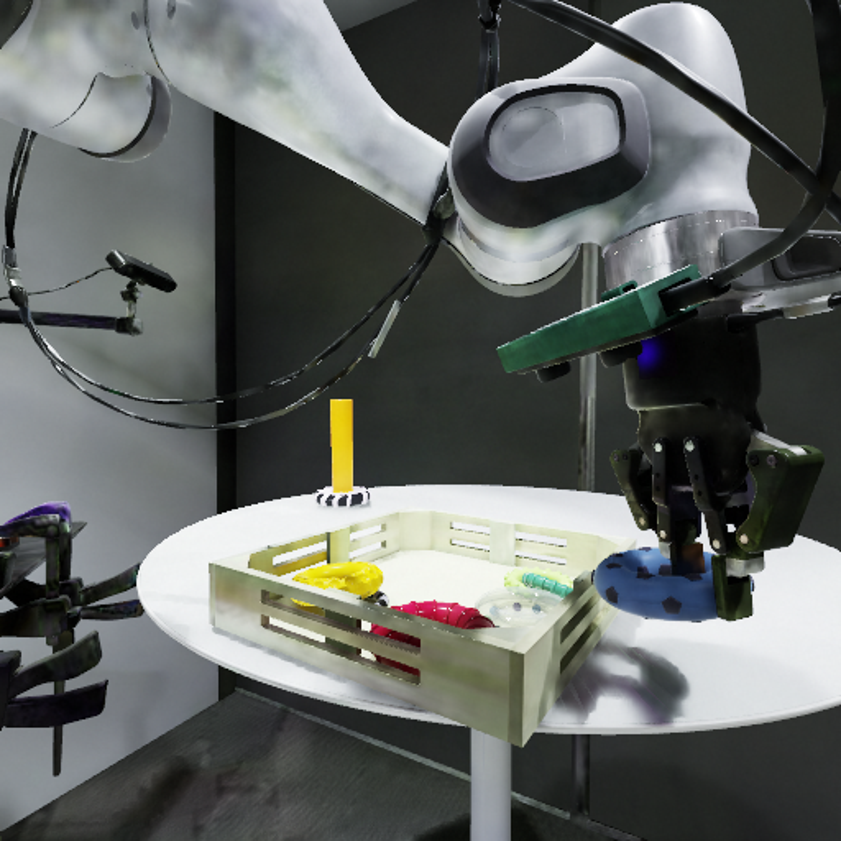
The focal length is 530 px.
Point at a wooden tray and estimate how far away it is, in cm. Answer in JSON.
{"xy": [508, 661], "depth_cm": 29.1}
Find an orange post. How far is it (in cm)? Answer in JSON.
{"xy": [344, 493], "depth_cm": 94.1}
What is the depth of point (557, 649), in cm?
33.3
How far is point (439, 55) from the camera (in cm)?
176.1
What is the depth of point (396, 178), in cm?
42.4
